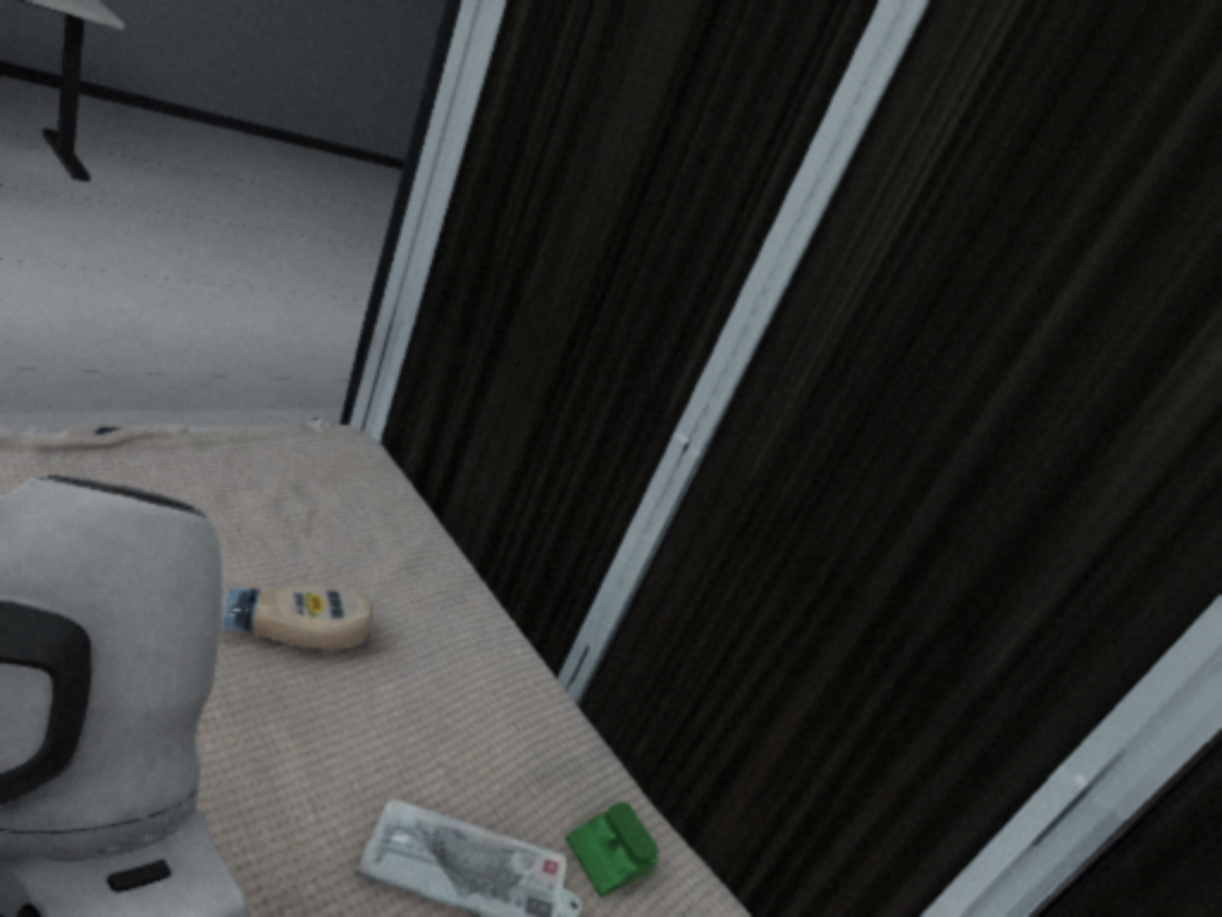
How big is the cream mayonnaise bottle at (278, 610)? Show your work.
Actual size ≈ 14.5 cm
Endpoints: (224, 604), (369, 622)
Size in the image = √((369 - 224)² + (622 - 604)²) = 146 px
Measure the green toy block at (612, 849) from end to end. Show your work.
Actual size ≈ 7.0 cm
Endpoints: (582, 868), (646, 830)
Size in the image = √((646 - 582)² + (868 - 830)²) = 74 px
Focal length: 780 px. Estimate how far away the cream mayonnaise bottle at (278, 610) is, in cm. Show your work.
Distance from the camera = focal length · actual size / size in the image = 780 · 14.5 / 146 = 77.5 cm
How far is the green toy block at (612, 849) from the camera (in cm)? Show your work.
Distance from the camera = focal length · actual size / size in the image = 780 · 7.0 / 74 = 73.8 cm
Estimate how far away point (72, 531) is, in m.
0.30
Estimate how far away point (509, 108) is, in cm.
117.0
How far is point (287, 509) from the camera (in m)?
1.02
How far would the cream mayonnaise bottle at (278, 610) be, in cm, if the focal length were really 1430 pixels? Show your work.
Distance from the camera = focal length · actual size / size in the image = 1430 · 14.5 / 146 = 142.0 cm
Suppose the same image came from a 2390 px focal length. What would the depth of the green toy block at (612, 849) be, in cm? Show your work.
Distance from the camera = focal length · actual size / size in the image = 2390 · 7.0 / 74 = 226.1 cm
